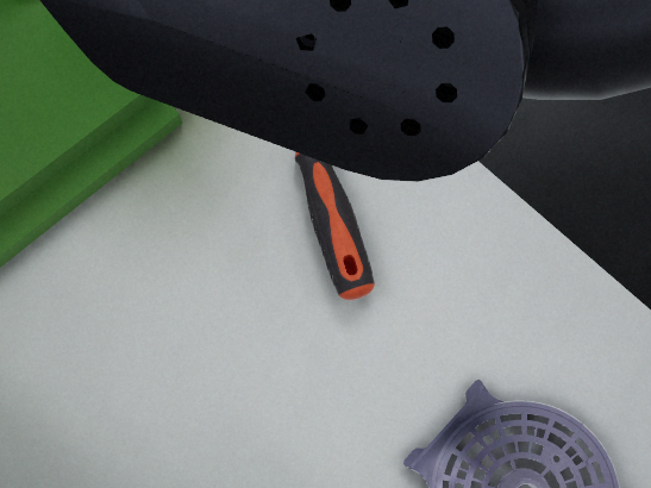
What's the distance between the purple-grey motor grille at (438, 454) and the surface at (542, 202)? Report lengths in centimeters. A rough figure will do. Tell me briefly. Answer: Just about 72cm.
Give the 3D distance separating the surface at (493, 255) and the surface at (617, 411). Report lengths in centimeters. A rough figure will do. Tell me briefly. Answer: Looks like 13cm.
Distance from the surface at (7, 173) to the surface at (574, 102)? Report lengths in centimeters. A rough figure will do. Tell me briefly. Answer: About 89cm, straight-line.
